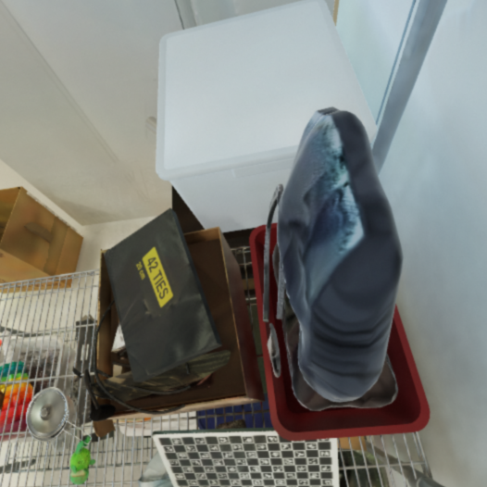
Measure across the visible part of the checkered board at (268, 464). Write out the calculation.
Real size ≈ 29.7 cm
Edge pixels: (163, 463), (337, 465)
Apparent size = √((337 − 163)² + (465 − 463)²) = 174 px
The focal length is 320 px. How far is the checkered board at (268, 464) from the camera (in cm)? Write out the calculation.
Depth = focal length × real size / apparent size = 320 × 29.7 / 174 = 54.6 cm
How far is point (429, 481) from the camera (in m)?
0.529
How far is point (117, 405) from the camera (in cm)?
54.2
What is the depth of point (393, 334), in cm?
50.4
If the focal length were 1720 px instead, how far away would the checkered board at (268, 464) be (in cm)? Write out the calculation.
Depth = focal length × real size / apparent size = 1720 × 29.7 / 174 = 293.6 cm
